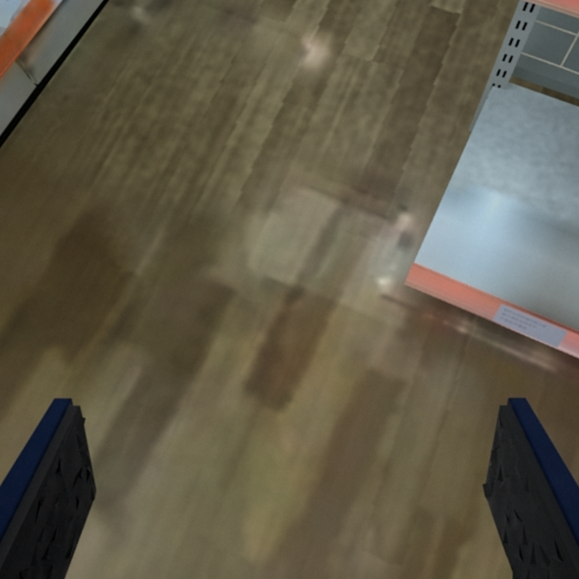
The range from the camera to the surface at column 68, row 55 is 47.8 inches.
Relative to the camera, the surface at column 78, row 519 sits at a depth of 5.2 inches.
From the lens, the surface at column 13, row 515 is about 4.3 inches away.
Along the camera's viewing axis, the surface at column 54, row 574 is 4.7 inches out.
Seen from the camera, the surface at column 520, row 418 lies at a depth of 5.1 inches.
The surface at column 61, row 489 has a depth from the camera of 4.9 inches.
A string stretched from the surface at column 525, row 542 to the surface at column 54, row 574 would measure 3.4 inches.
